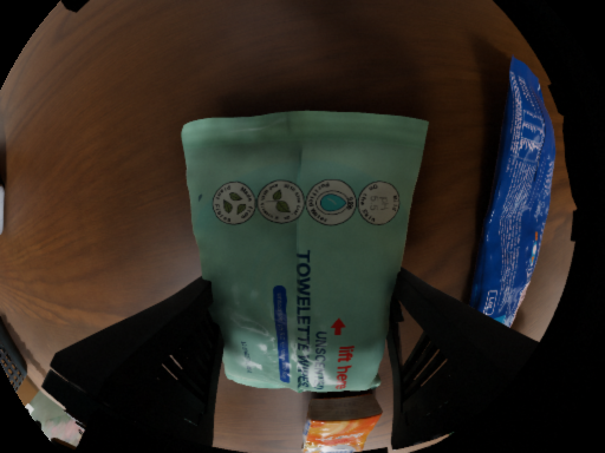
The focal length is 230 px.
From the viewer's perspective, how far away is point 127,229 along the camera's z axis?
10.4 centimetres

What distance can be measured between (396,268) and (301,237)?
3.5 centimetres

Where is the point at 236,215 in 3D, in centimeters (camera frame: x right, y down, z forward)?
(-2.1, -0.4, 7.1)

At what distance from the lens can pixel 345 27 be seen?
7.8cm

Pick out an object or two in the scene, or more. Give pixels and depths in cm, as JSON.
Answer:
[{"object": "blue packet", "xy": [515, 209], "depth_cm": 8.5}]

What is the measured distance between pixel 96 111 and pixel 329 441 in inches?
11.15

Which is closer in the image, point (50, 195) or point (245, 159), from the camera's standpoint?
point (245, 159)

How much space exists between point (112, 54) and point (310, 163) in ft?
0.464

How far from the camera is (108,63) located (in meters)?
0.075

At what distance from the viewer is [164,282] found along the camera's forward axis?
113 millimetres

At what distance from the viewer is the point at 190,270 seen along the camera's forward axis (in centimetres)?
11.1

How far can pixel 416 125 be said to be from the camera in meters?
0.065

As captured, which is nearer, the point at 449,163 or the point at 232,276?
the point at 232,276

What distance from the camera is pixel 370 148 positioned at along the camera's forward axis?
2.73 inches

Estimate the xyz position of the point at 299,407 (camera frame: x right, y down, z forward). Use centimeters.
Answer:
(-0.2, 15.1, 14.9)

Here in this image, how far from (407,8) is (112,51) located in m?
0.169

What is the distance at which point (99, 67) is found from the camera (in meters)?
0.075
